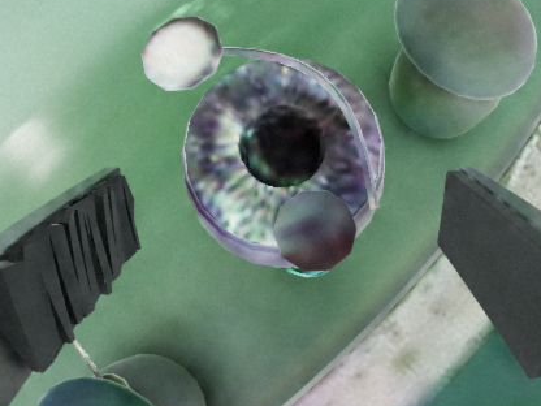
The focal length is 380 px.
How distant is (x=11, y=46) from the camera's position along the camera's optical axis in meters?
0.202

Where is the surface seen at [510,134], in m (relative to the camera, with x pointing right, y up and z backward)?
(0.127, 0.034, -0.173)

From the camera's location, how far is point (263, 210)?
77 millimetres

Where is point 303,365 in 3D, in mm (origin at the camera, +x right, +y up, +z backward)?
(14, -74, -164)

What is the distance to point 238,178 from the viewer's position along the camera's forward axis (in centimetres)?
7.9

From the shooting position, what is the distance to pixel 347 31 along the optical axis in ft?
0.614

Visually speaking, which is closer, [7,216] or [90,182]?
[90,182]

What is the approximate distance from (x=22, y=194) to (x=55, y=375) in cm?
9.9

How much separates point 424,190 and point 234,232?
4.90 inches

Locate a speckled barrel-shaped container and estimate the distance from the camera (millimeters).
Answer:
[256,133], 88 millimeters

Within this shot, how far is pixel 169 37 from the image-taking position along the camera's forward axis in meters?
0.074

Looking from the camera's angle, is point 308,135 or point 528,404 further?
point 528,404

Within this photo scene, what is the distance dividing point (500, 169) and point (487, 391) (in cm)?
11.2

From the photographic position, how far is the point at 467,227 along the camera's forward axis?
69mm

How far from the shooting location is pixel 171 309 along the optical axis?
17.1 cm

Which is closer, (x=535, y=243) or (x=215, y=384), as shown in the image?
(x=535, y=243)

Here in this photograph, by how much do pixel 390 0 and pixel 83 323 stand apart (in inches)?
9.44

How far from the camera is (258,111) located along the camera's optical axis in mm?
82
